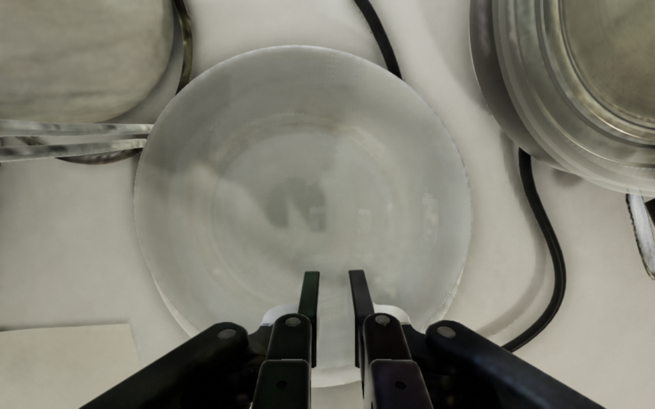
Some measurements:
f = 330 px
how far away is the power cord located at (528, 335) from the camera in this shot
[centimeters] 18.7 cm.
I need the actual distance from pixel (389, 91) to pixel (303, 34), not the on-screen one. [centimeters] 5.8 cm.
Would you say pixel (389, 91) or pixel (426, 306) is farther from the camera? Pixel (426, 306).
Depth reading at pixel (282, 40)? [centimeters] 16.7 cm.
